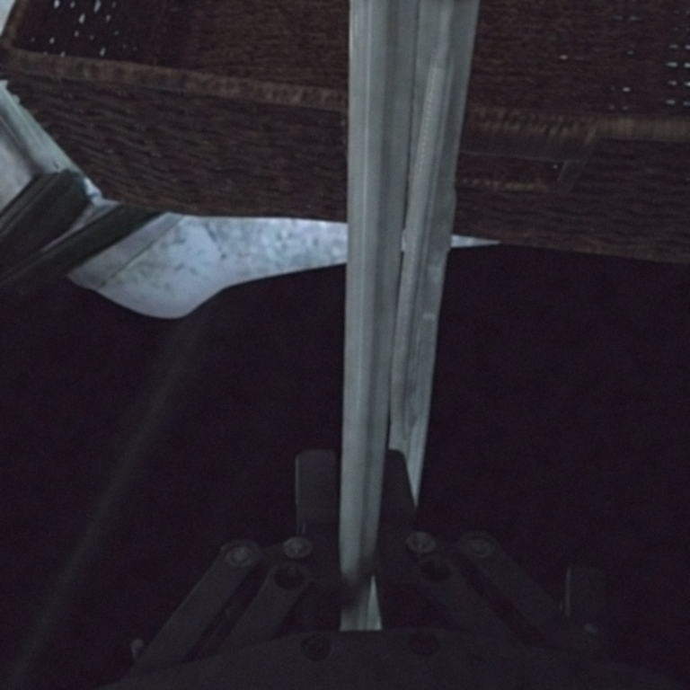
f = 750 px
- camera range to the spot at pixel 37,310: 130.8 cm
- the spot at pixel 76,338 vs the light grey plastic clothes hanger at 446,52 depth delta: 109.4 cm
- distance from camera to the spot at pixel 9,19: 28.0 cm
